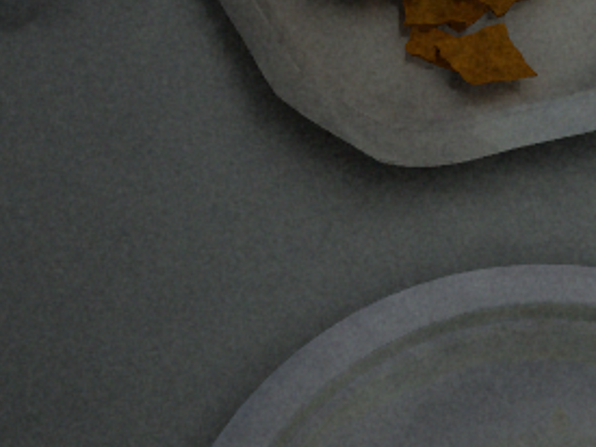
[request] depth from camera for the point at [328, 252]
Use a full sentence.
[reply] From where the picture was taken, the point at [328, 252] is about 245 mm away.
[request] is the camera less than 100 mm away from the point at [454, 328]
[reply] no
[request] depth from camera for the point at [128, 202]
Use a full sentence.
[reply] Measured from the camera, the point at [128, 202] is 259 mm away.
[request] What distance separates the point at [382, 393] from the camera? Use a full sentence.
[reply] The distance between the lens and the point at [382, 393] is 213 mm.
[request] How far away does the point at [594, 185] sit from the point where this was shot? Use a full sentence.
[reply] The range from the camera to the point at [594, 185] is 249 mm.
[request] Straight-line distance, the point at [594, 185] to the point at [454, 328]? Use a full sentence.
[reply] Measured in 3D, the distance from the point at [594, 185] to the point at [454, 328] is 61 mm.
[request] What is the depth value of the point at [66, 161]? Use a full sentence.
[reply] The camera sees the point at [66, 161] at a depth of 268 mm.
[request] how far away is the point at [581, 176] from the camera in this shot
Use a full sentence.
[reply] From the viewpoint of this photo, the point at [581, 176] is 250 mm away.
